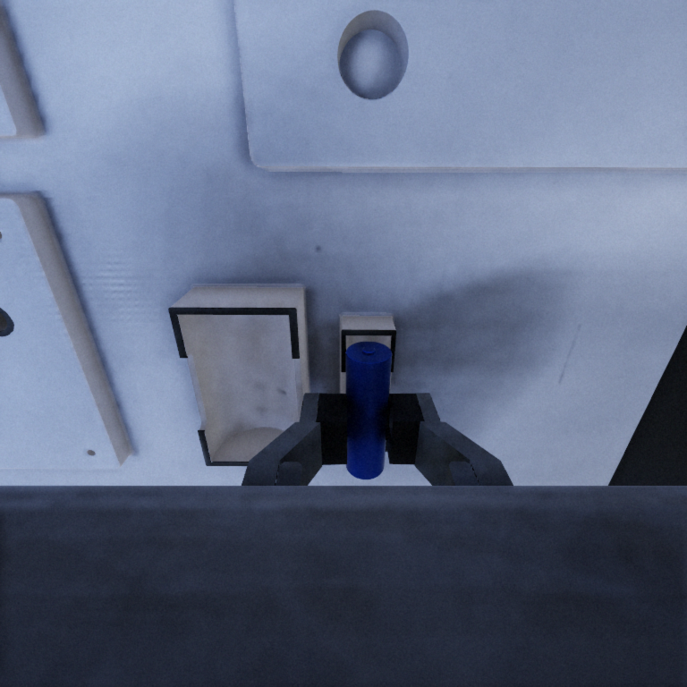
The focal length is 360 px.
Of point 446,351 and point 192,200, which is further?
point 446,351

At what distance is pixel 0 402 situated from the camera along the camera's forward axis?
0.14m

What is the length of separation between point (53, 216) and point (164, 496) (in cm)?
10.2

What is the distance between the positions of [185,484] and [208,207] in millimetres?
130

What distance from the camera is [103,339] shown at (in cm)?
13.6

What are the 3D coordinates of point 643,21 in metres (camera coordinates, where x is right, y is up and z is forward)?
(0.069, 0.074, 0.082)

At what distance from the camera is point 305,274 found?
124mm

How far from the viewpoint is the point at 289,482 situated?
0.277 feet

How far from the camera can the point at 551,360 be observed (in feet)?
0.46

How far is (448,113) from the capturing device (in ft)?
0.30

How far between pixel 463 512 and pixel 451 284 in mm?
79

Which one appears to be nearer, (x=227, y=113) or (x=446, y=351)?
(x=227, y=113)

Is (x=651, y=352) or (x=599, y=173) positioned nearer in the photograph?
(x=599, y=173)

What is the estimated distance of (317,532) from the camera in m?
0.07

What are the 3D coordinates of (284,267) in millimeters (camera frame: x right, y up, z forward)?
(-20, 26, 123)

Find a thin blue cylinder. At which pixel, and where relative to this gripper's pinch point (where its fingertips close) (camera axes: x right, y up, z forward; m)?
[373, 364], offset (0.001, 0.016, -0.021)

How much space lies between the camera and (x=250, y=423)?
152 mm

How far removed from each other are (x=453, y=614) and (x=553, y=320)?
11.1 cm
